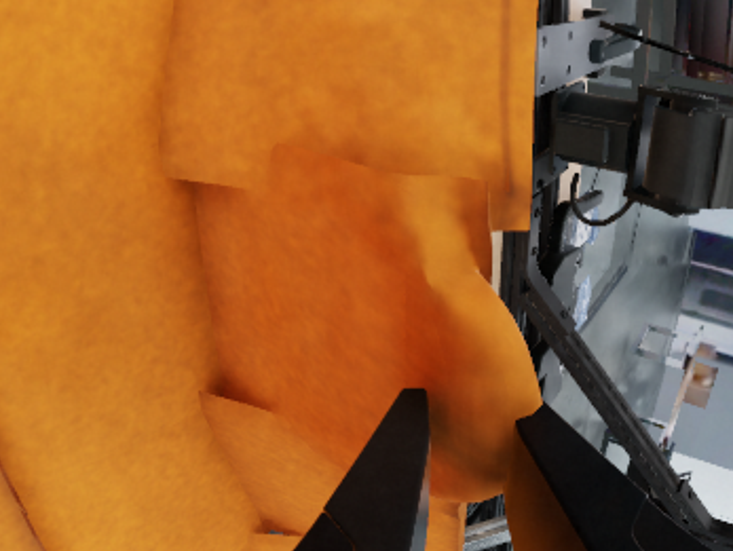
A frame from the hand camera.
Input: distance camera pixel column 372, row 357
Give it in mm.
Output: Pixel column 372, row 357 sits about 110 millimeters away.
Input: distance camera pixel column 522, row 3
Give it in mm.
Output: Pixel column 522, row 3 sits about 99 millimeters away.
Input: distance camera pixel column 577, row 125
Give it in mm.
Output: Pixel column 577, row 125 sits about 408 millimeters away.
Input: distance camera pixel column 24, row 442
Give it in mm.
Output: Pixel column 24, row 442 sits about 121 millimeters away.
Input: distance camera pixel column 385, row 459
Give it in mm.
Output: Pixel column 385, row 459 sits about 76 millimeters away.
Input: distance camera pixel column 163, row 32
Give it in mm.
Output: Pixel column 163, row 32 sits about 119 millimeters away.
